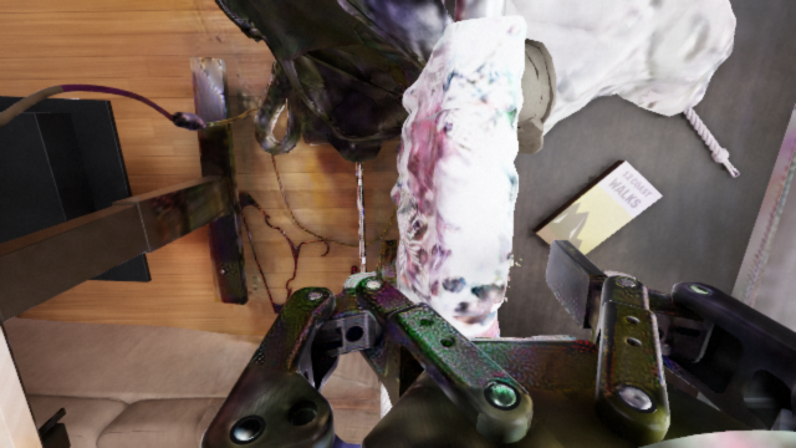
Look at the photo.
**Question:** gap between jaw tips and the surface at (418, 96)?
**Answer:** 87 mm.

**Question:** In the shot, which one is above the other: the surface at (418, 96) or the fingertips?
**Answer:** The surface at (418, 96).

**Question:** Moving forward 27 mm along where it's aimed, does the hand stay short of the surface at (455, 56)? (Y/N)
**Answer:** N.

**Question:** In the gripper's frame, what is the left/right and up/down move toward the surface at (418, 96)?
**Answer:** 23 mm left; 67 mm up.

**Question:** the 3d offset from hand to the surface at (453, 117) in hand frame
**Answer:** 10 mm left; 60 mm up; 7 mm forward.

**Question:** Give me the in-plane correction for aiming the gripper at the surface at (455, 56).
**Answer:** 10 mm left; 84 mm up.

